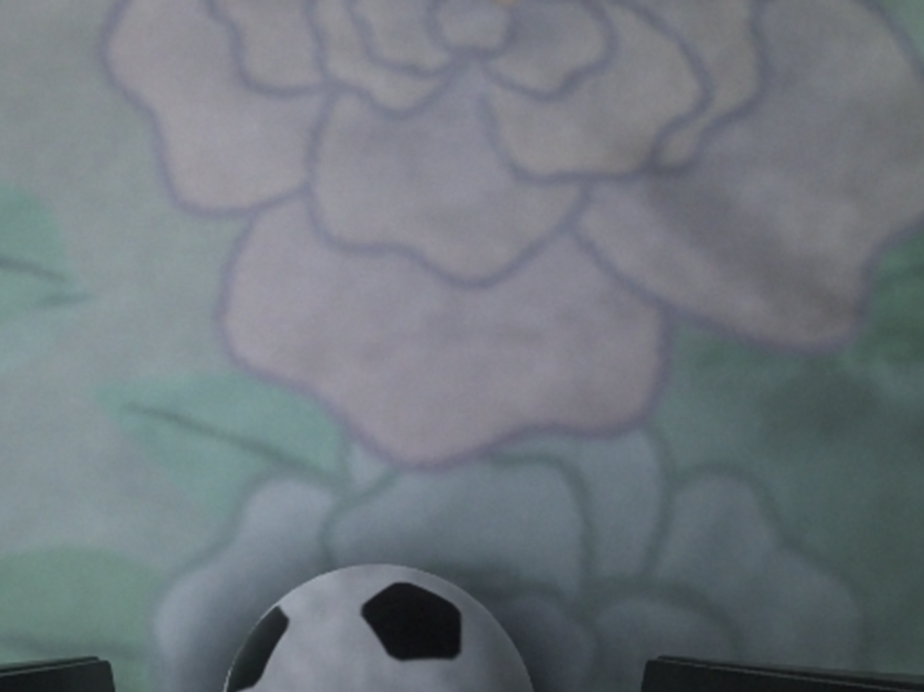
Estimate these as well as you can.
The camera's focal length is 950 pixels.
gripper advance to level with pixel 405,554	1.9 centimeters
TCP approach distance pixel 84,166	5.6 centimeters
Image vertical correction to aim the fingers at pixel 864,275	Up
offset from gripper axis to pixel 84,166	4.3 centimeters to the left, then 4.8 centimeters up
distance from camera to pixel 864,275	13.6 centimeters
